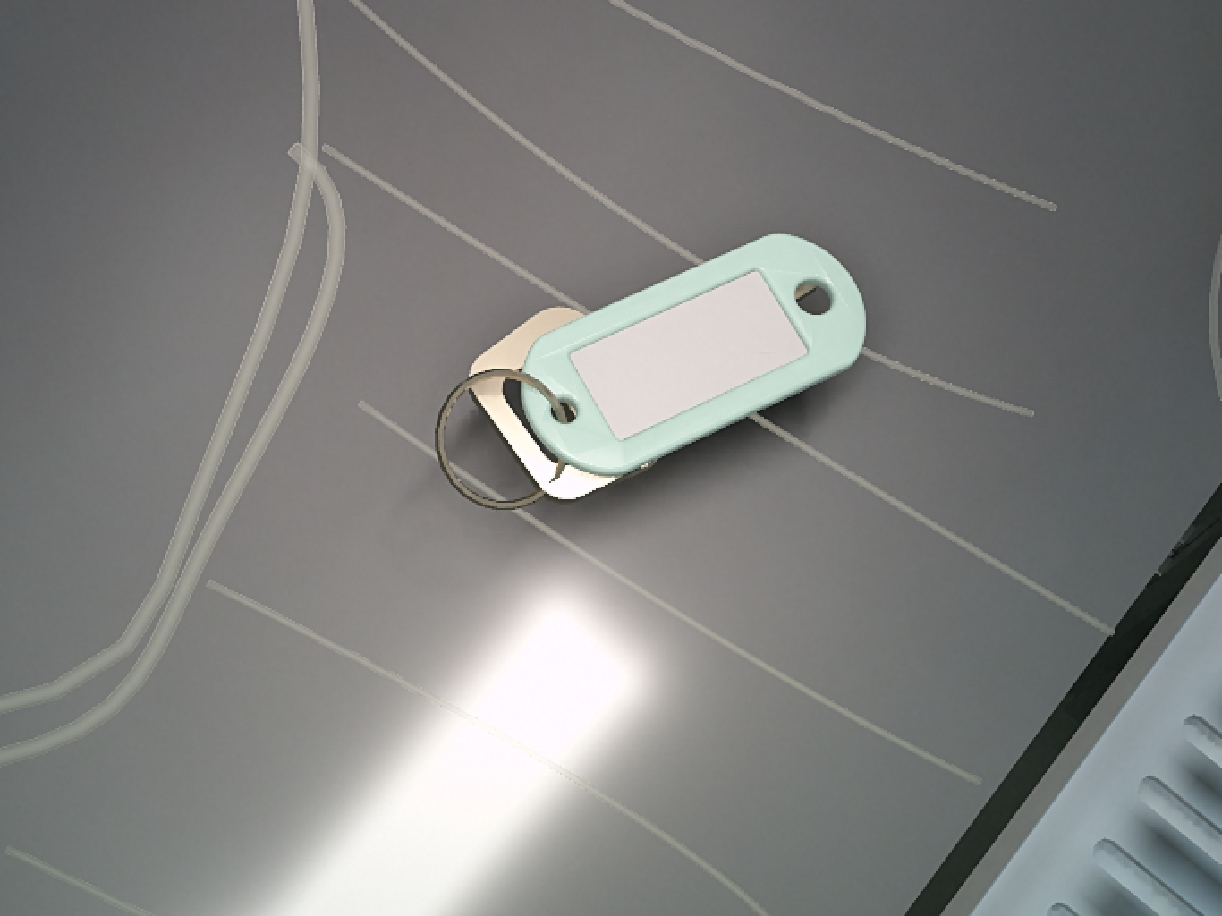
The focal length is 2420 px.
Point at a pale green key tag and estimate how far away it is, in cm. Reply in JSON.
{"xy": [711, 346], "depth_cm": 31.8}
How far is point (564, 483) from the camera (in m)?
0.310
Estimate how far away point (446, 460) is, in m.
0.305
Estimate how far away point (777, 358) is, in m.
0.319
